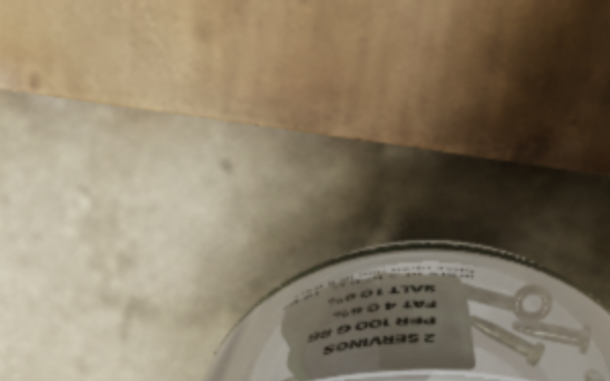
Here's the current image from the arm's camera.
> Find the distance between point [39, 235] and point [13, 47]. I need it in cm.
~4.9 cm
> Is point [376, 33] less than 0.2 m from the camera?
Yes
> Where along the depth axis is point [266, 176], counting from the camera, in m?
~0.183 m
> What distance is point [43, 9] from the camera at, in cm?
~15.3 cm
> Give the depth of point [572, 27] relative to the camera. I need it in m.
~0.142 m
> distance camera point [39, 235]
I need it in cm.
~19.5 cm
